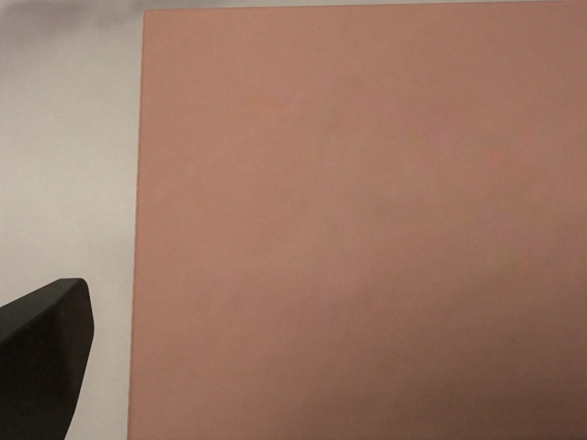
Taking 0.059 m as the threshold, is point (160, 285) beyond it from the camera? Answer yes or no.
yes
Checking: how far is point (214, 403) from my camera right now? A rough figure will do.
about 0.07 m
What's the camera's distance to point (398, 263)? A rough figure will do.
about 0.08 m
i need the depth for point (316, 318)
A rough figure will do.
about 0.08 m
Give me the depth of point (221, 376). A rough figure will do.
about 0.07 m
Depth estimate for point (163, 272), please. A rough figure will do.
about 0.08 m
